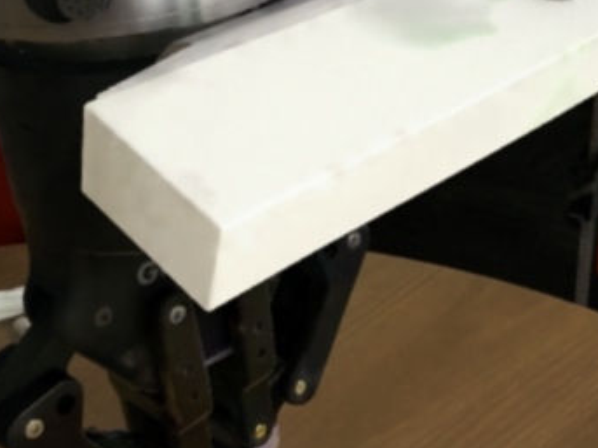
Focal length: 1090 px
Input: Now determine: the spot at pixel <541, 265> or the spot at pixel <588, 239>, which is farther from the camera?
Output: The spot at pixel <541, 265> lies farther out.
Input: Which is further off, the spot at pixel <360, 196> or the spot at pixel <567, 248>?
Output: The more distant is the spot at pixel <567, 248>.
Input: Seen from the camera, which is farther off, the spot at pixel <565, 232> or the spot at pixel <46, 18>?
Output: I think the spot at pixel <565, 232>.
Input: What depth would a depth sensor at the camera report for the spot at pixel <356, 400>?
Output: About 22.7 inches from the camera.
Input: Kindly provide the distance between the spot at pixel <567, 248> and the spot at pixel <360, 196>.
Output: I'd say 79.5 inches.
Input: In the actual world, the spot at pixel <565, 232> is how far from the spot at pixel <356, 400>?
Output: approx 66.9 inches
